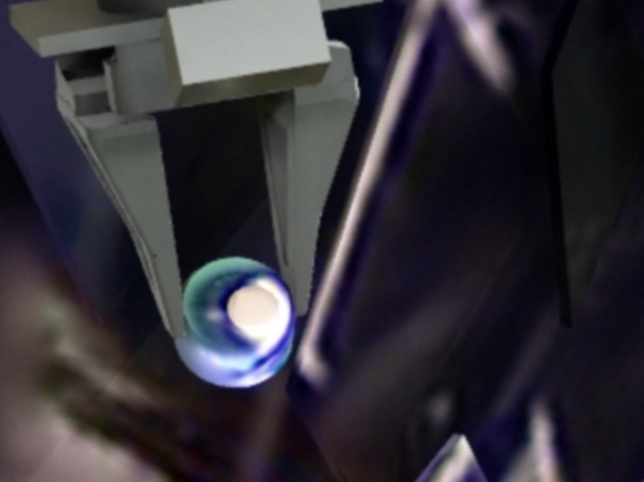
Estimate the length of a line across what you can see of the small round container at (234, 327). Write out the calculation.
True size ≈ 3.9 cm
Edges: (226, 386), (245, 259)
Size in pixels = √((245 − 226)² + (386 − 259)²) = 128 px
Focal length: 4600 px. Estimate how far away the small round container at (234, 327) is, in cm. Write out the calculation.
Depth = focal length × true size / size in pixels = 4600 × 3.9 / 128 = 140.2 cm
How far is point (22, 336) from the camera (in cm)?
179.6
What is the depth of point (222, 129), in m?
1.83
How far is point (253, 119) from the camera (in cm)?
183.6
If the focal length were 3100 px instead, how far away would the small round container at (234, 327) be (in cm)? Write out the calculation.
Depth = focal length × true size / size in pixels = 3100 × 3.9 / 128 = 94.5 cm
